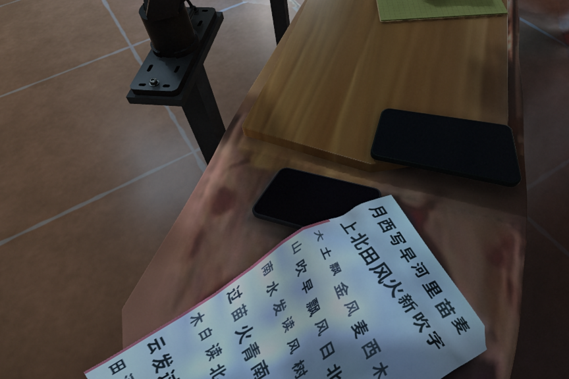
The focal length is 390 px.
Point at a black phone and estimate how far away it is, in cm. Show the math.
Location: (481, 149)
Edges: (376, 129), (517, 158)
Size in pixels = √((517 − 376)² + (158 − 129)²) = 144 px
Physical size ≈ 16.0 cm
Depth = focal length × physical size / size in pixels = 390 × 16.0 / 144 = 43.3 cm
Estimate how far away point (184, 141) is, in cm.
114.7
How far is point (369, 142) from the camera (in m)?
0.476
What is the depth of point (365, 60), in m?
0.565
